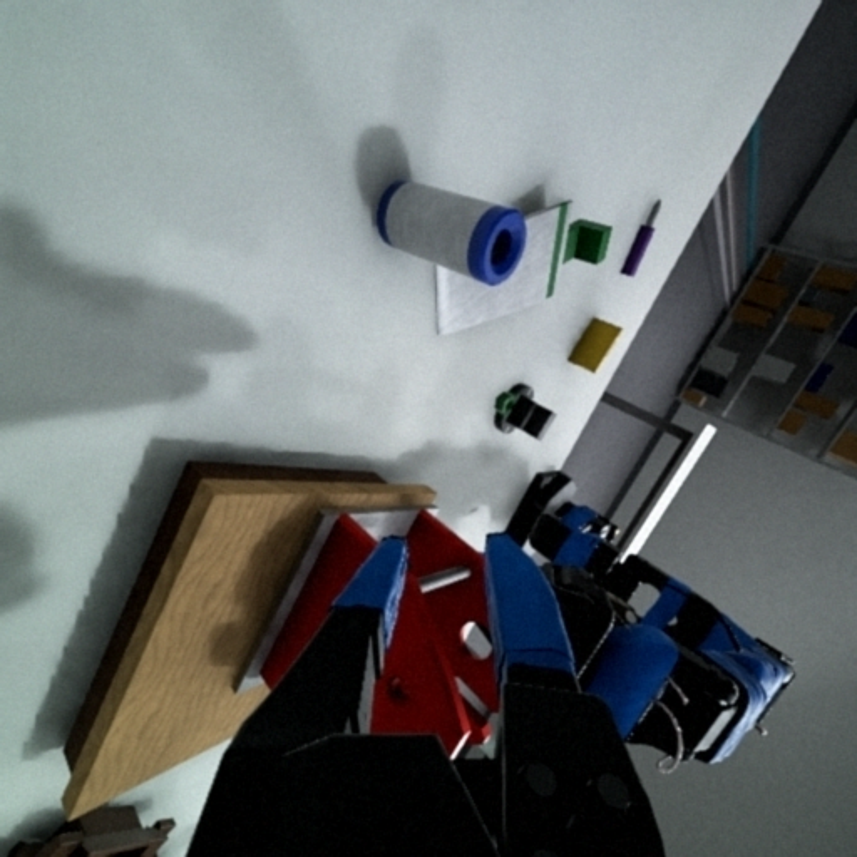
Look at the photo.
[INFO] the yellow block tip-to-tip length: 0.04 m
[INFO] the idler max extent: 0.06 m
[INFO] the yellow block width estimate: 0.03 m
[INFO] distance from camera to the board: 0.16 m
